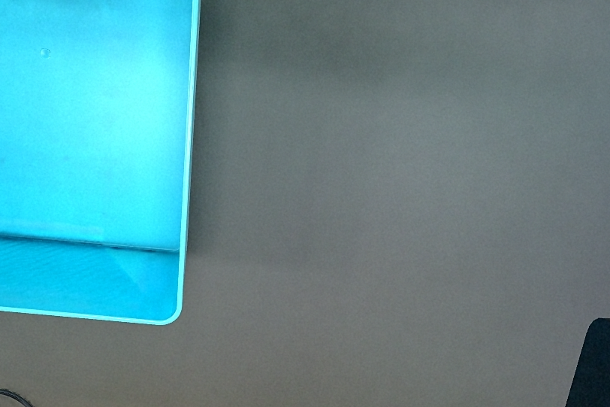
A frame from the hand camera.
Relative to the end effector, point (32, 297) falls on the left.
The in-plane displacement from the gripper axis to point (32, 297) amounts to 147 millimeters left and 167 millimeters down.
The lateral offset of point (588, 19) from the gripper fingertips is 242 millimeters right.
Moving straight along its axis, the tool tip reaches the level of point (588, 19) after 373 millimeters.
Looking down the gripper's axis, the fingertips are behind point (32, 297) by 288 millimeters.
